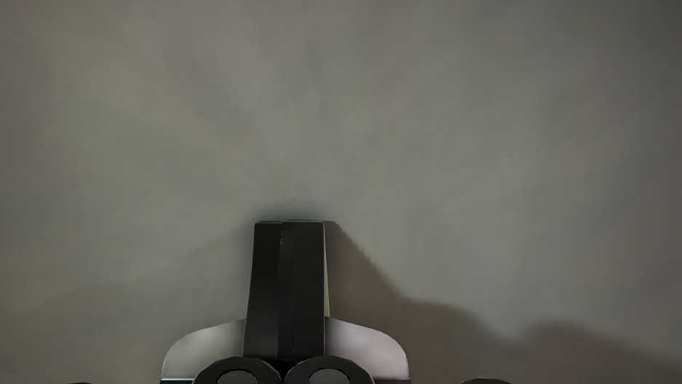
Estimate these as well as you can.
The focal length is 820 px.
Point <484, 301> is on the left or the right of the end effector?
right
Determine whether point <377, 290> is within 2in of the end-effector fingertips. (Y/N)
Y.
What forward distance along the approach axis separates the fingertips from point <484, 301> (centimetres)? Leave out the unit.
1.3
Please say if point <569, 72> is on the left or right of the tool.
right
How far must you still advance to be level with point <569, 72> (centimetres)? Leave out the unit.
0.9
